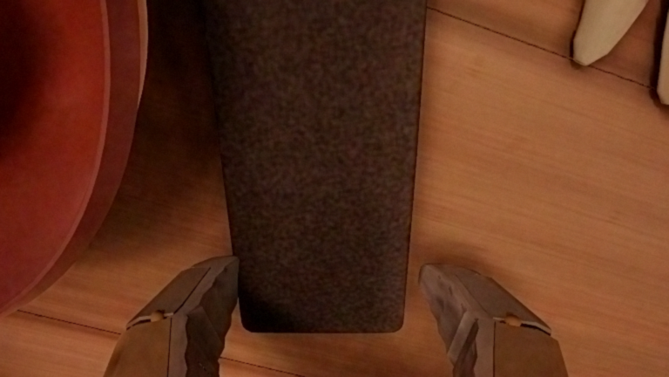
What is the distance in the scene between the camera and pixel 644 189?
13.4cm

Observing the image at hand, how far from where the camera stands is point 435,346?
0.531 feet

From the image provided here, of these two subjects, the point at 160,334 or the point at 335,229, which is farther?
the point at 335,229

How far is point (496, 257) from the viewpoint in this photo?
0.145m

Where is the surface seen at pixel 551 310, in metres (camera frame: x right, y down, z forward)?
(0.086, 0.048, 0.154)

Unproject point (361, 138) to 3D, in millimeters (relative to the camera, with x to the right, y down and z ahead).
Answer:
(7, -13, 98)

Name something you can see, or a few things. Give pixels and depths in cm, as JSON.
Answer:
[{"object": "black eraser", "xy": [302, 166], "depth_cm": 10.1}]

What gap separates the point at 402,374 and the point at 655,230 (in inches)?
4.38

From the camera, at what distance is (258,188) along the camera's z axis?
104 millimetres

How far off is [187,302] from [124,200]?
2.43 inches

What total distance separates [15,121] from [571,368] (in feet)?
0.737

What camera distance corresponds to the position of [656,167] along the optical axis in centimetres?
13.1

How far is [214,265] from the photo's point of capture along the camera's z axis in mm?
107

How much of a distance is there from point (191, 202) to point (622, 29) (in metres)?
0.141

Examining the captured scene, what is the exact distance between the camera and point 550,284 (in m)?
0.150

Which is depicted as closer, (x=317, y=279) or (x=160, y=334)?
(x=160, y=334)

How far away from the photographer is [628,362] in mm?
165
